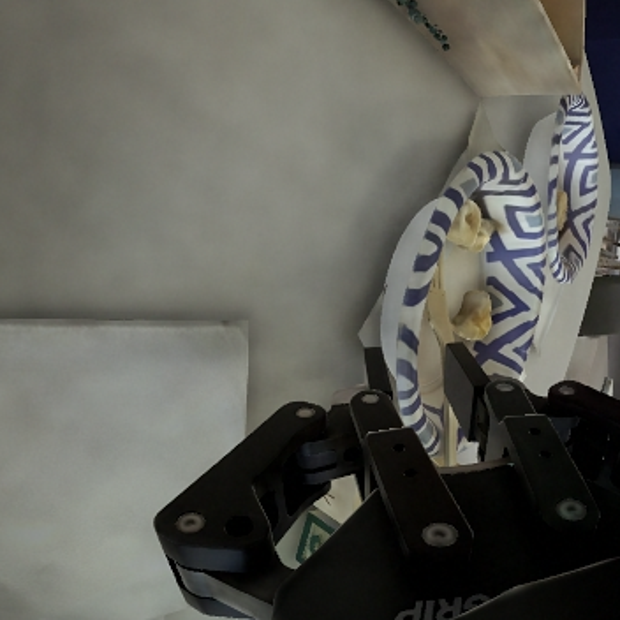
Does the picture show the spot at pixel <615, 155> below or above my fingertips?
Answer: above
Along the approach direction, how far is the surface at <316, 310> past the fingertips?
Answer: approximately 0.007 m
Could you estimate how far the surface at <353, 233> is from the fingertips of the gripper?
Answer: approximately 0.059 m
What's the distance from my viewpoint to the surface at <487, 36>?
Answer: approximately 0.172 m
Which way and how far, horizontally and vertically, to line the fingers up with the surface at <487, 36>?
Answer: right by 0.039 m; up by 0.140 m
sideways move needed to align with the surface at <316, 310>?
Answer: left by 0.037 m
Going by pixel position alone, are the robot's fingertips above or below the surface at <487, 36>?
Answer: below
